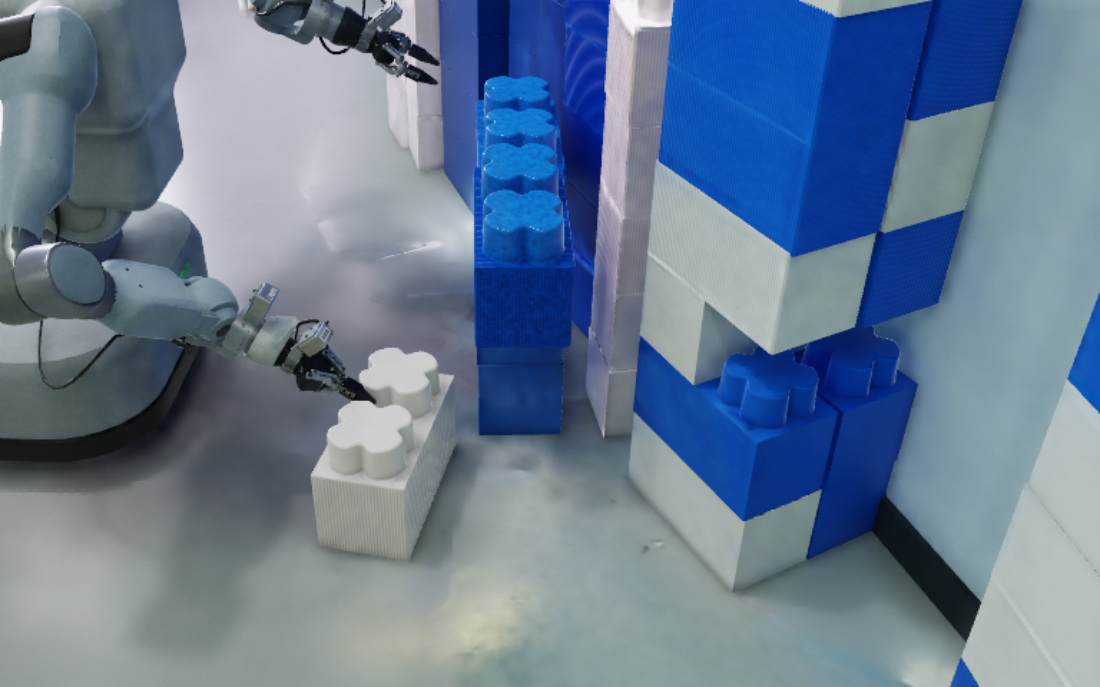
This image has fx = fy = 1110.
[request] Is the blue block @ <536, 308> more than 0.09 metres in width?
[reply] Yes.
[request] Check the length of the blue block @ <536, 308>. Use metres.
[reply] 0.33 metres.
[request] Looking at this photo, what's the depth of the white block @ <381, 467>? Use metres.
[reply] 1.67 metres.
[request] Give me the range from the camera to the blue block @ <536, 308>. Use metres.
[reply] 1.68 metres.
